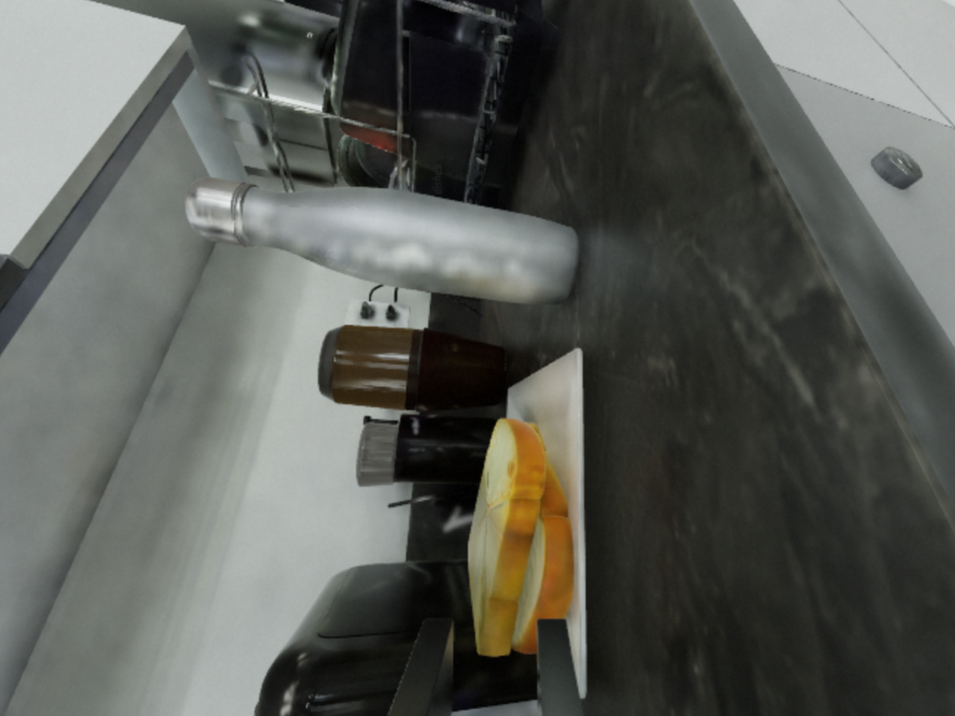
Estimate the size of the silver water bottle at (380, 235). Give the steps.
Actual span ~ 25.7 cm
Endpoints: (185, 200), (576, 271)
Span in pixels = sqrt((576 - 185)**2 + (271 - 200)**2) = 397 px
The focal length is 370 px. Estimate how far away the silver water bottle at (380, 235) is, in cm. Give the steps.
Depth = focal length * actual span / span in pixels = 370 * 25.7 / 397 = 24.0 cm
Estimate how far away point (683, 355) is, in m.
0.16
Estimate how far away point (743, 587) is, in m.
0.12
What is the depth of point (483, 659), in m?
0.24
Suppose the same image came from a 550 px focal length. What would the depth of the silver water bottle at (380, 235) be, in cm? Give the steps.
Depth = focal length * actual span / span in pixels = 550 * 25.7 / 397 = 35.6 cm
